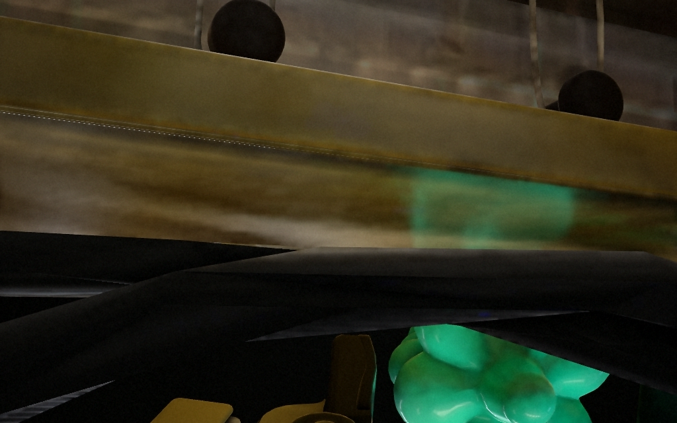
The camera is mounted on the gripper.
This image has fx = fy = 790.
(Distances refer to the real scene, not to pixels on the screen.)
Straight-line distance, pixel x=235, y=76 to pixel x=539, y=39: 204 millimetres.
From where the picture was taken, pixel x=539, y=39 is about 266 millimetres away.
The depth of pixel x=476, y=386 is 141 millimetres.
